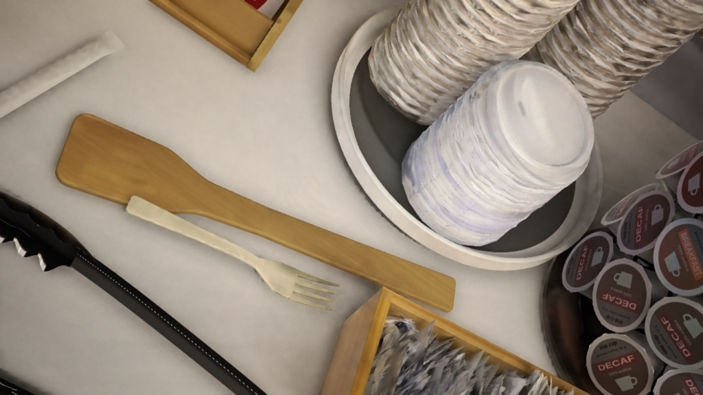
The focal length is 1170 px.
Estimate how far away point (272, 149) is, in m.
0.82
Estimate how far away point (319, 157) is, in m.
0.84
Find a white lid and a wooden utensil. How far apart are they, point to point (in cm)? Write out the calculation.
White lid: pixel (552, 141), depth ≈ 78.1 cm
Wooden utensil: pixel (127, 156), depth ≈ 76.1 cm
Gap in the image plane ≈ 28.1 cm
Depth gap = 78.1 − 76.1 = 2.0 cm
Distance = √(gap in the image plane² + depth gap²) = √(28.1² + 2.0²) = 28.2 cm
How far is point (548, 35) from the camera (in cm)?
84.2
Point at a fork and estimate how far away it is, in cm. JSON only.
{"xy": [285, 284], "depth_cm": 77.2}
